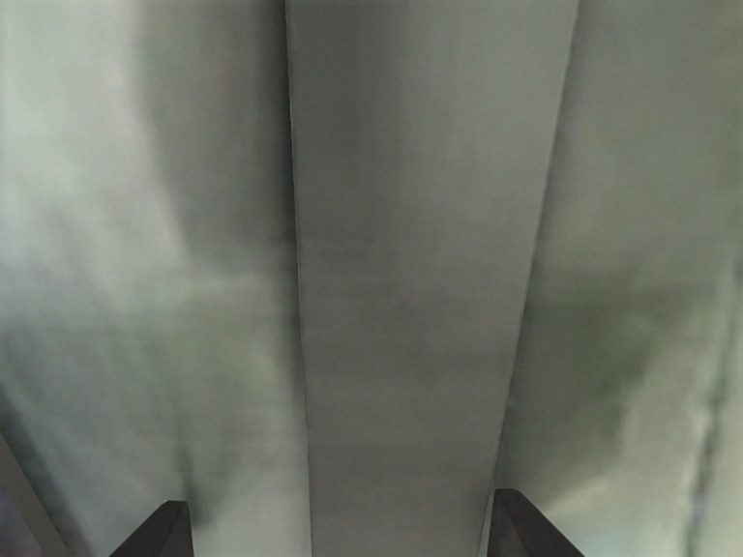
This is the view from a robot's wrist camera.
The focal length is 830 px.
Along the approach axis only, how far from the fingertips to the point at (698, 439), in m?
0.008 metres
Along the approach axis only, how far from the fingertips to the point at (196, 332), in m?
0.005 metres
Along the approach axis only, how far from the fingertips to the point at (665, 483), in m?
0.007 metres
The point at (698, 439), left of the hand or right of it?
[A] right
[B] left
[A] right
